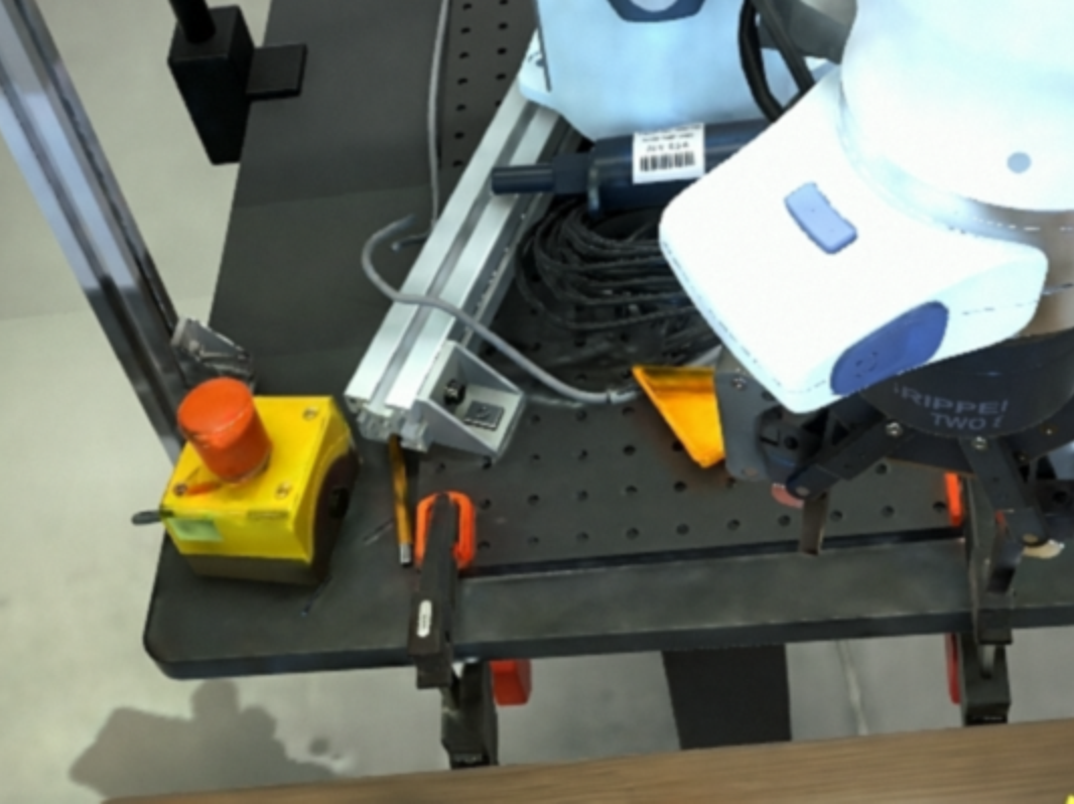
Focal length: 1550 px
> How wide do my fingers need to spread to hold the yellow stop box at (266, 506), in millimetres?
The physical width of the yellow stop box at (266, 506) comes out to 90 millimeters.
